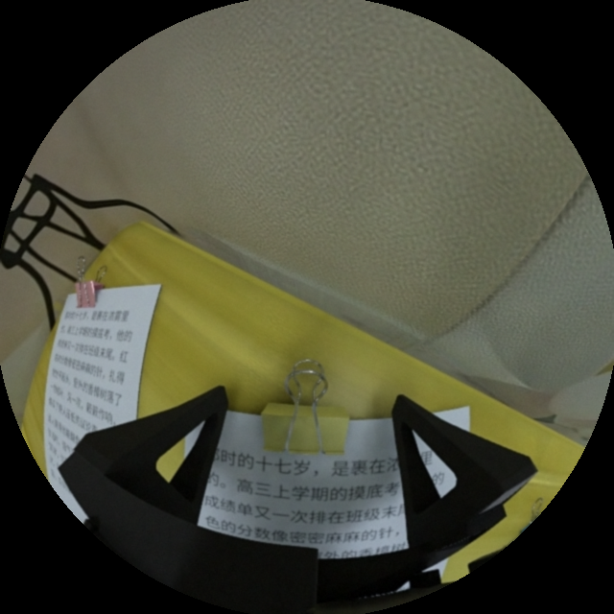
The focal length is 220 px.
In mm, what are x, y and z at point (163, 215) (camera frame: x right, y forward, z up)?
(-157, 184, 100)

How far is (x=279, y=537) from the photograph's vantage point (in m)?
0.083

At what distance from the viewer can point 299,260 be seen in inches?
4.95

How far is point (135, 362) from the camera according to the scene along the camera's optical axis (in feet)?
0.449

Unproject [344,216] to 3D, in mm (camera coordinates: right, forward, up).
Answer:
(16, 83, 37)

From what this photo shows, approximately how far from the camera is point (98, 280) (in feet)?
0.591

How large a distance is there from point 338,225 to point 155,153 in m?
0.134

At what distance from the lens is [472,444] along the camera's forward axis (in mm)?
44

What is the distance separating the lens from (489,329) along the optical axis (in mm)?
83

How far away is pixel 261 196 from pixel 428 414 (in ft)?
0.401

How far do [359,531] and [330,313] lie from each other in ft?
0.563

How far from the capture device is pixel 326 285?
13.6 centimetres

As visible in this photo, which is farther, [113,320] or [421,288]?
[113,320]

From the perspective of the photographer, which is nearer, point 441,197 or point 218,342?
point 441,197

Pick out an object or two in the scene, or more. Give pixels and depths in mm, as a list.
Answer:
- pink binder clip [89, 288]: 156 mm
- yellow binder clip [292, 425]: 105 mm

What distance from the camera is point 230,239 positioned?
0.151m

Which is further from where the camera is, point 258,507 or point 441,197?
point 258,507
